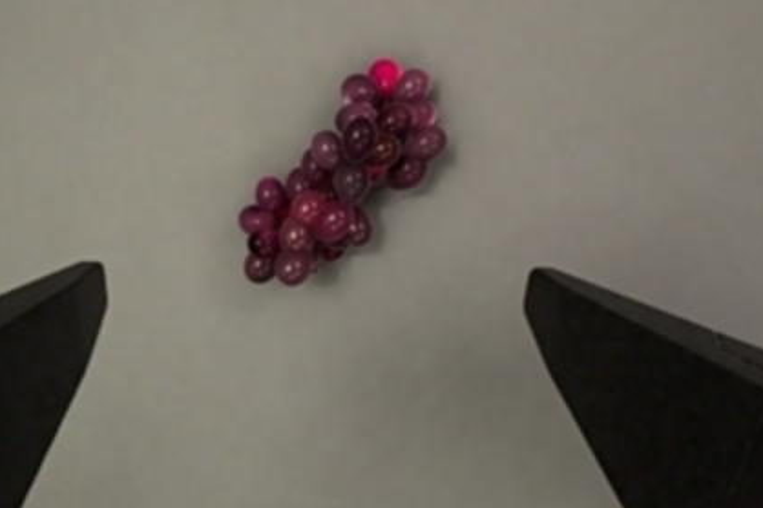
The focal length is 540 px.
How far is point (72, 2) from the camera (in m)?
0.346
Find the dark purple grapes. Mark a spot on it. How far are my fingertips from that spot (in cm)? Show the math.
Where the fingertips would meet: pixel (321, 290), depth: about 11.1 cm
Dark purple grapes: pixel (294, 247), depth: about 26.3 cm
Ahead = object depth - fingertip depth = 26.3 - 11.1 = 15.2 cm
Right of the fingertips: about -1.2 cm
Down from the fingertips: about 0.4 cm
Straight-line distance = sqrt(ahead^2 + right^2 + down^2) = sqrt(15.2^2 + (-1.2)^2 + 0.4^2) = 15.3 cm
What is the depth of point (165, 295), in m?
0.323
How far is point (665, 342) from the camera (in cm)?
7.6
